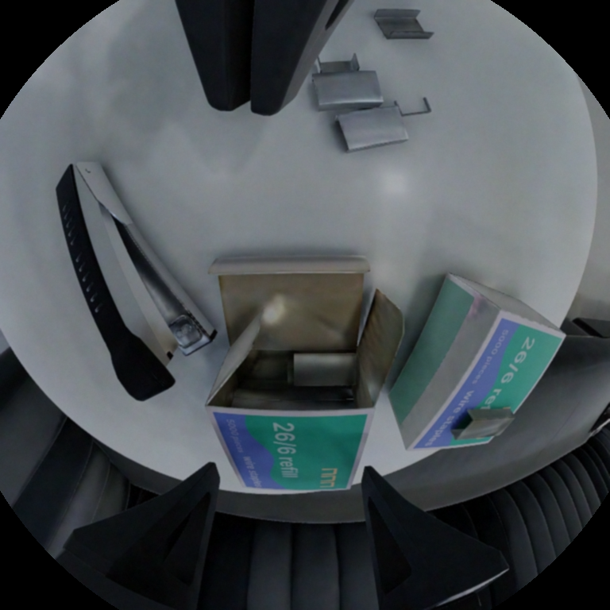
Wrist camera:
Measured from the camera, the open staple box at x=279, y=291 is 0.09 meters away.
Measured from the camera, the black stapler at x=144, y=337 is 0.06 meters away.
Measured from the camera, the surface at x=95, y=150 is 0.06 meters away.
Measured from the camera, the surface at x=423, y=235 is 0.08 meters away.
